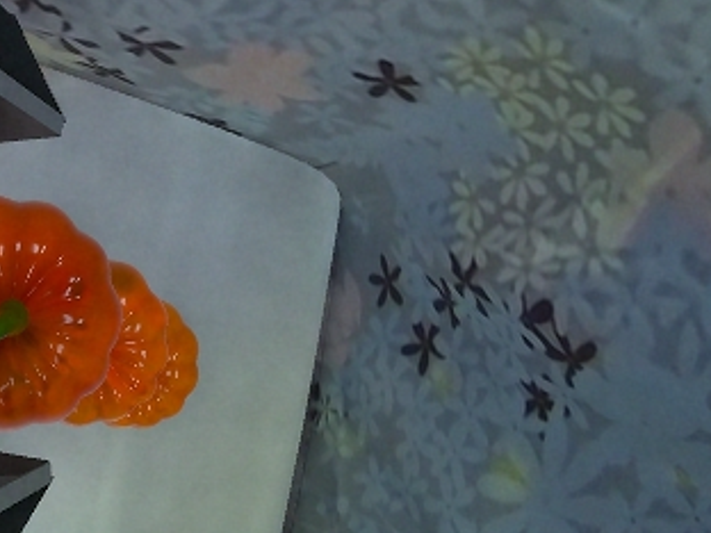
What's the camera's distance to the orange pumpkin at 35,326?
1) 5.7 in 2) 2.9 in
1

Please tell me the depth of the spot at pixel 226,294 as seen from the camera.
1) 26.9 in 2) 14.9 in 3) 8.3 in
2

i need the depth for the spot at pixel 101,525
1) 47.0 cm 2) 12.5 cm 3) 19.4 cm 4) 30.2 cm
4

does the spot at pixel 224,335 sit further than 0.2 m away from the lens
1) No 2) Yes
2

